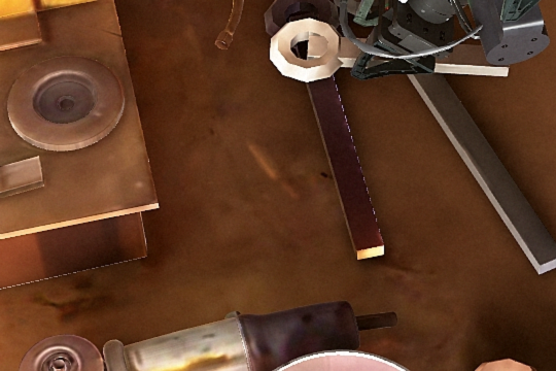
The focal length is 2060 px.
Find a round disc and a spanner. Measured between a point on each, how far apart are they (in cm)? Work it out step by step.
Round disc: at (62, 89), depth ≈ 178.5 cm
Spanner: at (342, 54), depth ≈ 191.1 cm
Difference in the image plane ≈ 24.6 cm
Depth difference = 191.1 - 178.5 = 12.6 cm
Total distance = √(difference in the image plane² + depth difference²) = √(24.6² + 12.6²) = 27.6 cm
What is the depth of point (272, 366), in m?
1.699
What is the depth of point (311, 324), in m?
1.704
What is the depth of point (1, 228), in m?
1.704
